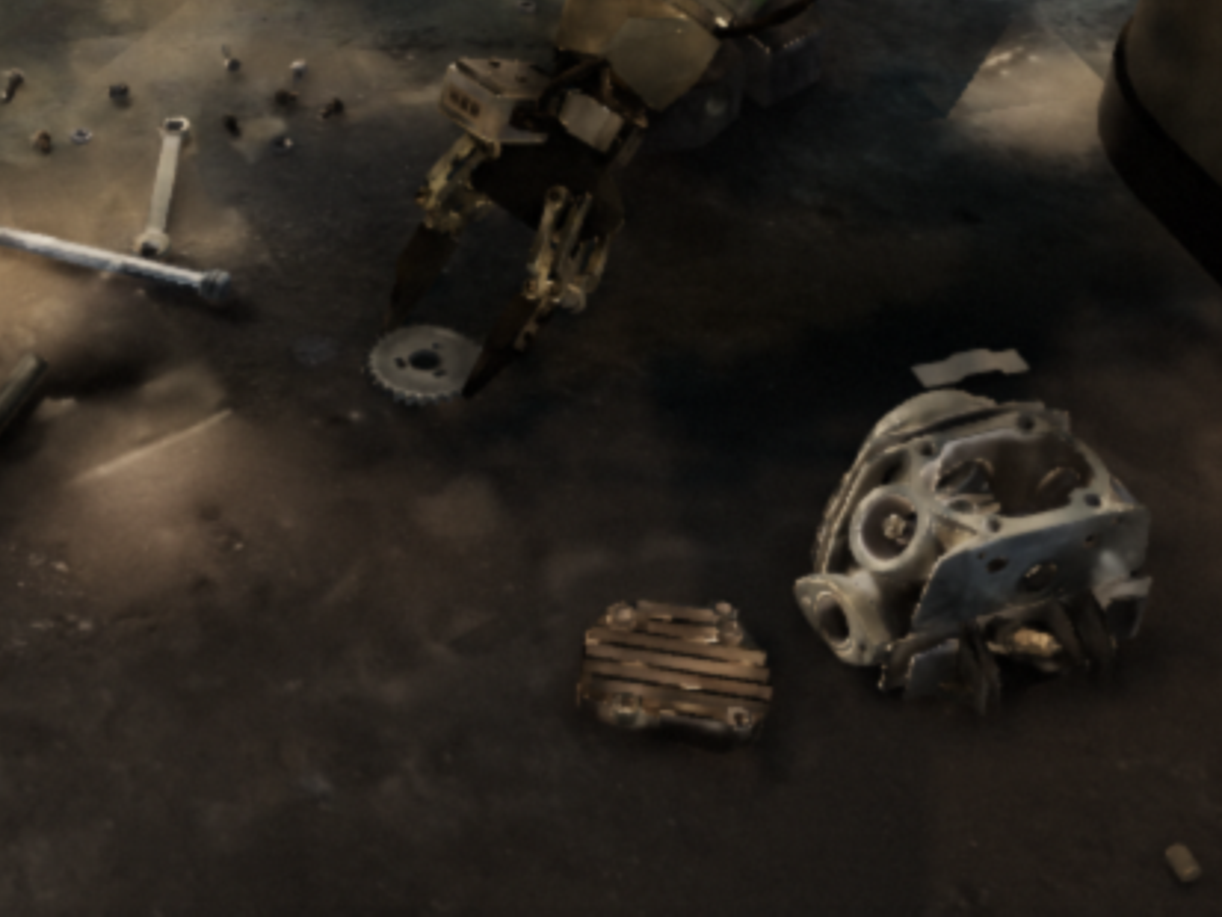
| proximity winner the finned cover located at (705, 687) vs the silver combination spanner located at (155, 220) | the finned cover |
| width of the finned cover located at (705, 687) in scene | 8.6 cm |
